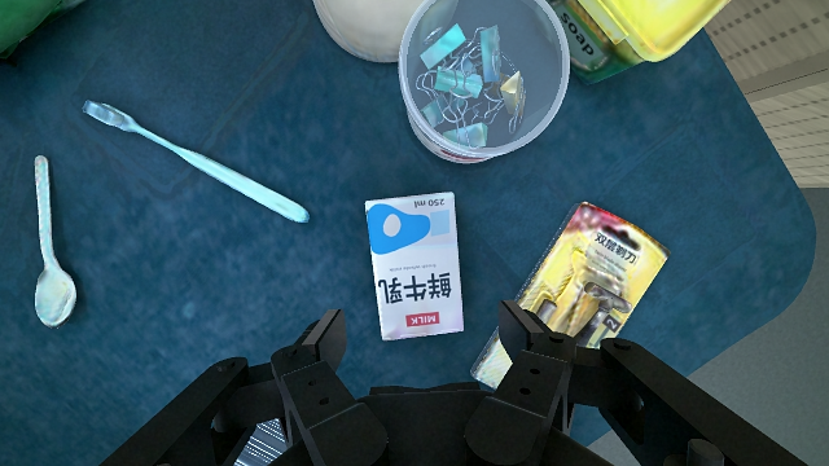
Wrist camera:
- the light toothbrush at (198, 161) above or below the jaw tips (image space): above
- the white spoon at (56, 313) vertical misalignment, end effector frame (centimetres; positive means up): -3.8
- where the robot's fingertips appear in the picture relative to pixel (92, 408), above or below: above
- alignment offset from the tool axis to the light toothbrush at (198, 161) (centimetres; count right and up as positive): (-17.8, 9.1)
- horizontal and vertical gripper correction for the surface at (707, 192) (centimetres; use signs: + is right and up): (24.5, 6.6)
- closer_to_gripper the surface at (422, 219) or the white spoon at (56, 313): surface at (422, 219)
